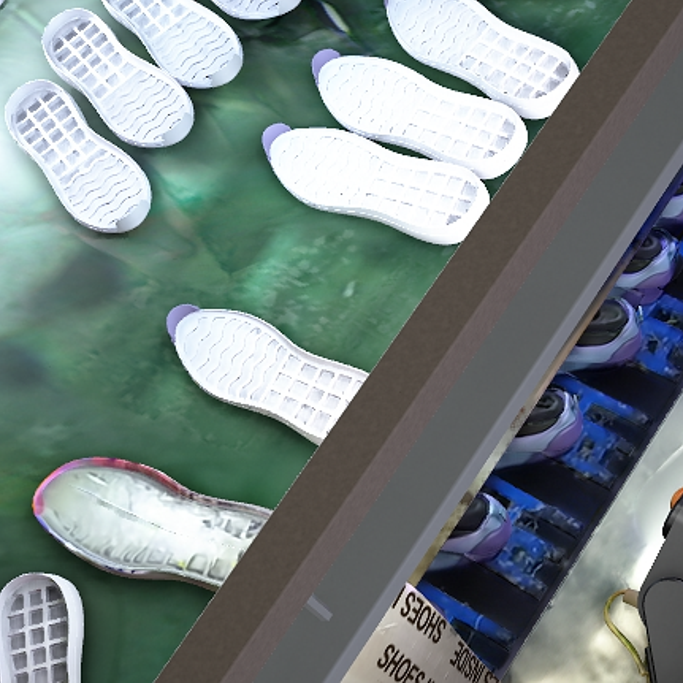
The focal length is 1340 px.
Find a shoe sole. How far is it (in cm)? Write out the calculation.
Pixel: (146, 538)
Opposite edges: (127, 576), (164, 474)
Span in pixels = sqrt((164 - 127)**2 + (576 - 474)**2) = 109 px
Physical span ~ 9.1 cm
Depth = focal length * physical span / span in pixels = 1340 * 9.1 / 109 = 111.9 cm
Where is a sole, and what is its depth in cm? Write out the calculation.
Pixel: (83, 186)
Opposite edges: (50, 183), (99, 136)
Span in pixels = sqrt((99 - 50)**2 + (183 - 136)**2) = 68 px
Physical span ~ 6.6 cm
Depth = focal length * physical span / span in pixels = 1340 * 6.6 / 68 = 130.1 cm
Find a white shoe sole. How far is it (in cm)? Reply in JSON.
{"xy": [414, 194], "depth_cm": 121.2}
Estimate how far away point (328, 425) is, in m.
1.12
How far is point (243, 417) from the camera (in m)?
1.17
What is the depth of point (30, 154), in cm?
132.2
